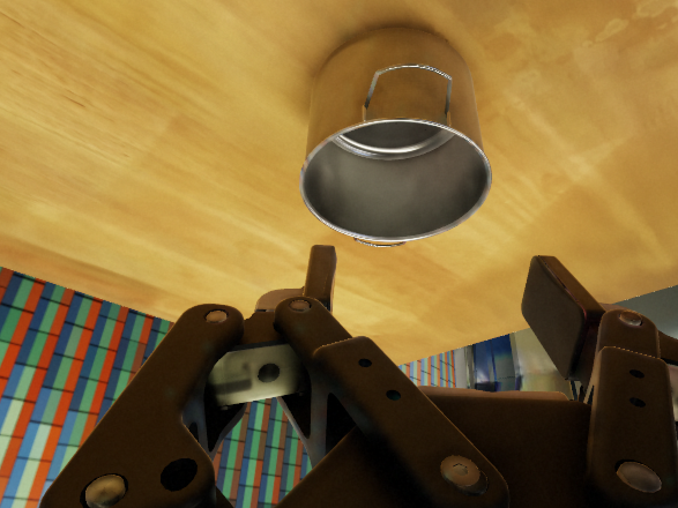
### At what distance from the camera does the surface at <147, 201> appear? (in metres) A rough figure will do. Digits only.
0.38

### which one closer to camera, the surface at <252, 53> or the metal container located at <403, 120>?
metal container located at <403, 120>

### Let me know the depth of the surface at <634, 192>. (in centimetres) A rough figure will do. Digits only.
35

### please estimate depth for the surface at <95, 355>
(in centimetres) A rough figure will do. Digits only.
72

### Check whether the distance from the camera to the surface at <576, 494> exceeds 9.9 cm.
No

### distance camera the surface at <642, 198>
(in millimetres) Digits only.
359

